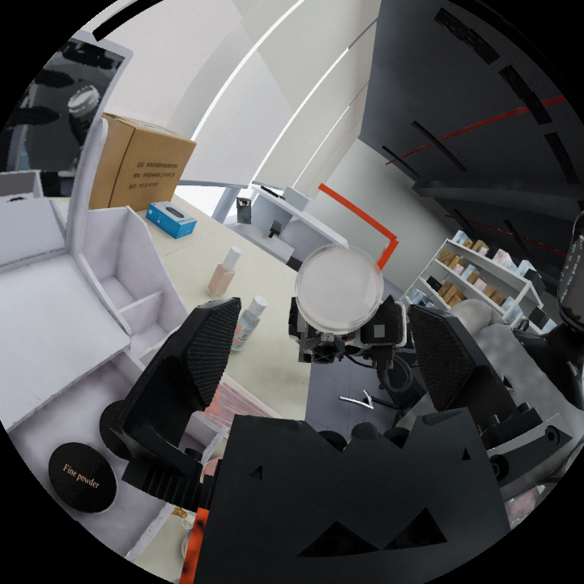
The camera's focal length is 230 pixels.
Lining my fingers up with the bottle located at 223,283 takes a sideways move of 17.5 centimetres to the left.
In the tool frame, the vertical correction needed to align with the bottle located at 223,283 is 13.5 centimetres down.
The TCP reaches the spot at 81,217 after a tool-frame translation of 20.4 centimetres to the left, 4.9 centimetres up and 3.8 centimetres forward.
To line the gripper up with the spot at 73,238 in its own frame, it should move 23.3 centimetres to the left and 3.0 centimetres up.
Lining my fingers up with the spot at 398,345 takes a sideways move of 8.2 centimetres to the right.
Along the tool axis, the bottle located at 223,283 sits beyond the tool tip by 27.4 centimetres.
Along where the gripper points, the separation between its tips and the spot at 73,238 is 4.1 centimetres.
